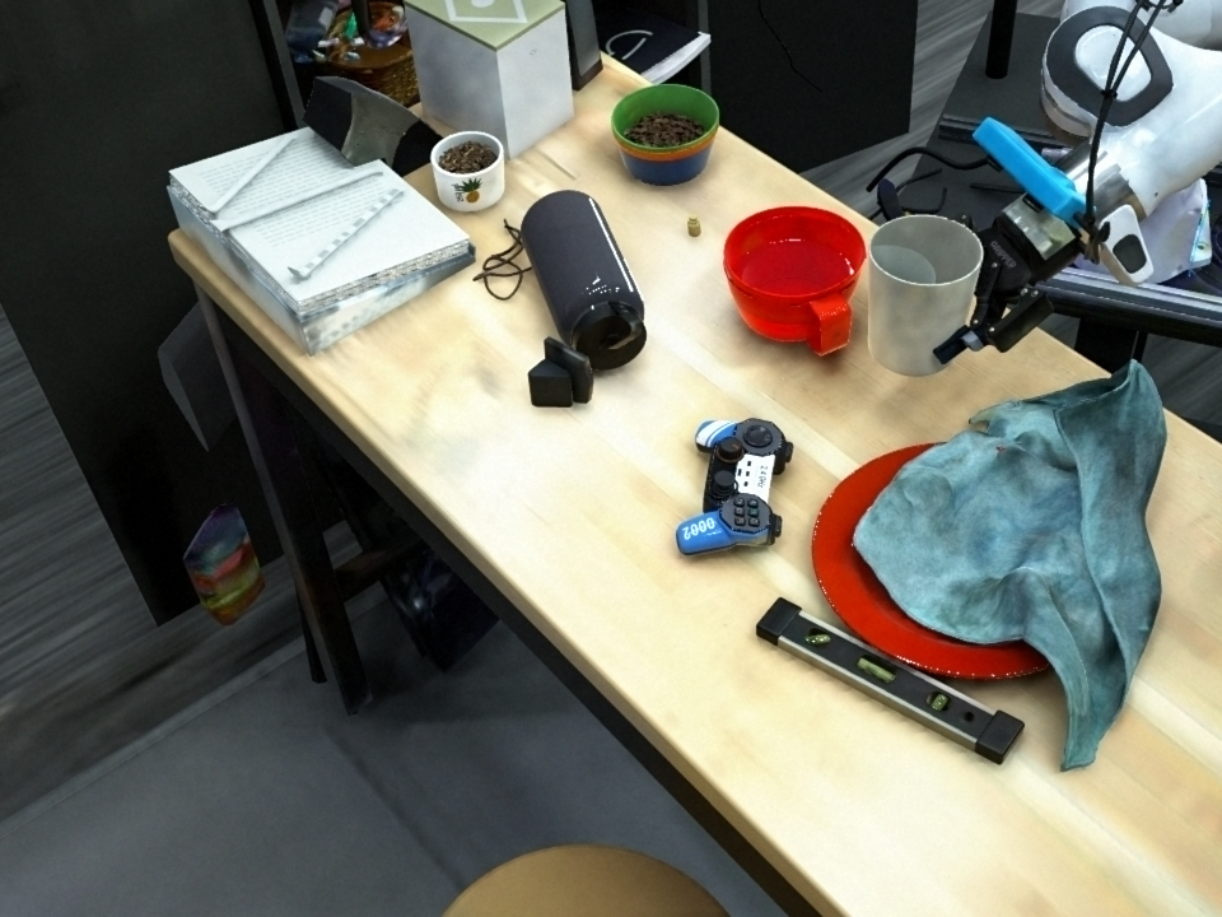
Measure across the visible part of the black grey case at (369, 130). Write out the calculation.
Real span ≈ 15.6 cm
Opposite edges: (310, 97), (427, 162)
Apparent span = √((427 - 310)² + (162 - 97)²) = 134 px
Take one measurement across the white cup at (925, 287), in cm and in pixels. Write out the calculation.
Real span ≈ 14.3 cm
Opposite edges: (925, 215), (925, 375)
Apparent span = 375 - 215 = 160 px
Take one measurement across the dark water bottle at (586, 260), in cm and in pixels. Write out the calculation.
Real span ≈ 8.9 cm
Opposite edges: (537, 280), (618, 248)
Apparent span = √((618 - 537)² + (280 - 248)²) = 87 px
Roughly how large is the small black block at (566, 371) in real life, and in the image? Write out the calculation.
Real span ≈ 6.4 cm
Opposite edges: (528, 371), (591, 371)
Apparent span = 591 - 528 = 63 px
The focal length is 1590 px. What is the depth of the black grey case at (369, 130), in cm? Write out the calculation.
Depth = focal length × real span / apparent span = 1590 × 15.6 / 134 = 185.1 cm
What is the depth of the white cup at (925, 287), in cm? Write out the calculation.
Depth = focal length × real span / apparent span = 1590 × 14.3 / 160 = 142.1 cm
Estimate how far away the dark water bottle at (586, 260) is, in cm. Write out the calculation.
Depth = focal length × real span / apparent span = 1590 × 8.9 / 87 = 162.7 cm
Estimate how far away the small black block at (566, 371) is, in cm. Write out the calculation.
Depth = focal length × real span / apparent span = 1590 × 6.4 / 63 = 161.5 cm
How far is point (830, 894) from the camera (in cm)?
120.4
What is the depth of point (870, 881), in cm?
120.7
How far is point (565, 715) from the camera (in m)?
2.50
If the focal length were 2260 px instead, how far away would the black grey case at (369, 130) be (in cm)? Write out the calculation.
Depth = focal length × real span / apparent span = 2260 × 15.6 / 134 = 263.1 cm
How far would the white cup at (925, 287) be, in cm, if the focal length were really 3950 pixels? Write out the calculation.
Depth = focal length × real span / apparent span = 3950 × 14.3 / 160 = 353.0 cm
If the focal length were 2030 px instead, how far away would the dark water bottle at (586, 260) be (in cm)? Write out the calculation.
Depth = focal length × real span / apparent span = 2030 × 8.9 / 87 = 207.7 cm
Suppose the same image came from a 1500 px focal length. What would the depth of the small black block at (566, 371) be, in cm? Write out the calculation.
Depth = focal length × real span / apparent span = 1500 × 6.4 / 63 = 152.4 cm
